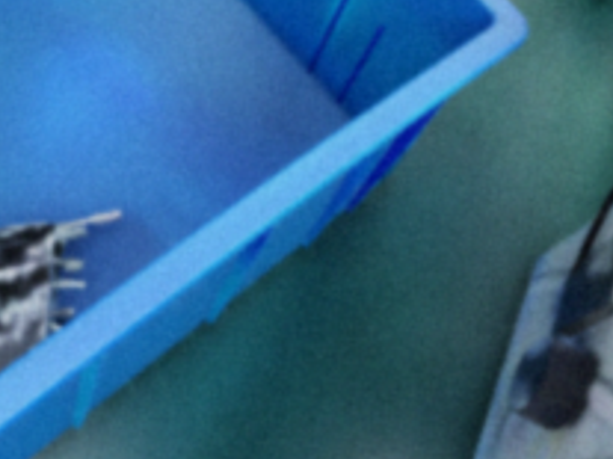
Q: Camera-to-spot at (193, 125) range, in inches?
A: 21.4 inches
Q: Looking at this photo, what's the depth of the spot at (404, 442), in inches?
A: 20.0 inches
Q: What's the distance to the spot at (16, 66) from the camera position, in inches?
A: 20.6 inches
